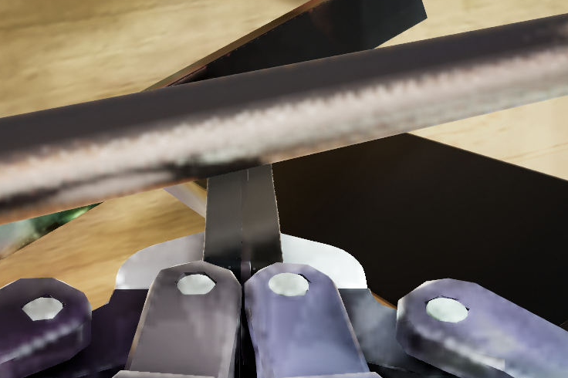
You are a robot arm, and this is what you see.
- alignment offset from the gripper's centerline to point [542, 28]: right 5.6 centimeters, up 2.6 centimeters
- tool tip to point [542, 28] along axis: 1.9 centimeters
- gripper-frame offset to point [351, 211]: right 7.1 centimeters, down 19.6 centimeters, forward 33.7 centimeters
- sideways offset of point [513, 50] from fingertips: right 4.9 centimeters
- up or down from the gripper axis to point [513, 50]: up
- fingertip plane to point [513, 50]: 1.2 centimeters
